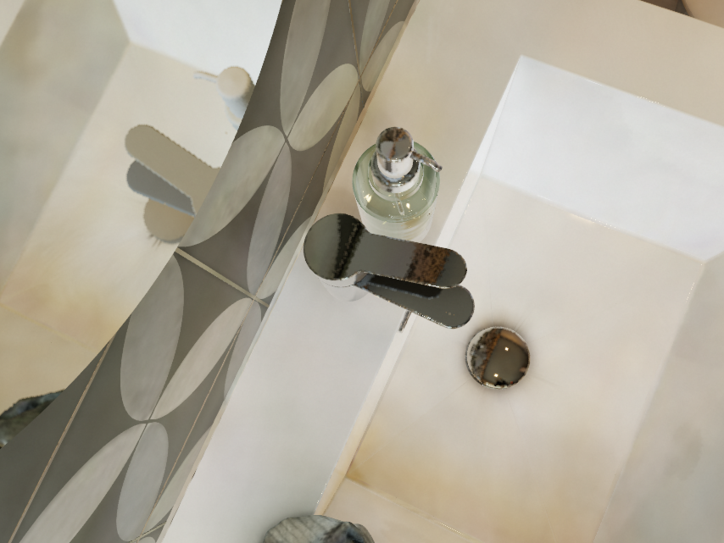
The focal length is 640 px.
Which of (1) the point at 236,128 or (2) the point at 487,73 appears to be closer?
(1) the point at 236,128

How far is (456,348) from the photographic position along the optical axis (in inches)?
28.75

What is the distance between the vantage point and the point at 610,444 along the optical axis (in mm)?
697

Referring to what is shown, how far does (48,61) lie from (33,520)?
0.253m

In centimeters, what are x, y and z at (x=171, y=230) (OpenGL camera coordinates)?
(-9.7, 2.1, -32.0)

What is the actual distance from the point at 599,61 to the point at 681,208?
180 mm

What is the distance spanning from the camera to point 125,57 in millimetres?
230

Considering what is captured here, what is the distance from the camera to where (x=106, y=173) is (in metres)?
0.247

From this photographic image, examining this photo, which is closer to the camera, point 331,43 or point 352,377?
point 331,43

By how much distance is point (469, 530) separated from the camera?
27.16 inches

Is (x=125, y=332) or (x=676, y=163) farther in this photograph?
(x=676, y=163)

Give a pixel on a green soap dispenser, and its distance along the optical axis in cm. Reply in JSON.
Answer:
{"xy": [393, 202], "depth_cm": 50.4}

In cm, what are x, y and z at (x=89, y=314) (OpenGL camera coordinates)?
(-12.1, -1.9, -27.7)

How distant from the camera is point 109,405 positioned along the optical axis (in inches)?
14.31

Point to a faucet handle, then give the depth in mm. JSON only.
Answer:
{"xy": [347, 249], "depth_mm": 475}

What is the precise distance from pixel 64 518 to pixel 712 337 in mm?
615

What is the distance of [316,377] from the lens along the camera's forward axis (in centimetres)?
60.6

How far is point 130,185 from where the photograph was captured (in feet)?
0.875

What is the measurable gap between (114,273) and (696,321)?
2.047ft
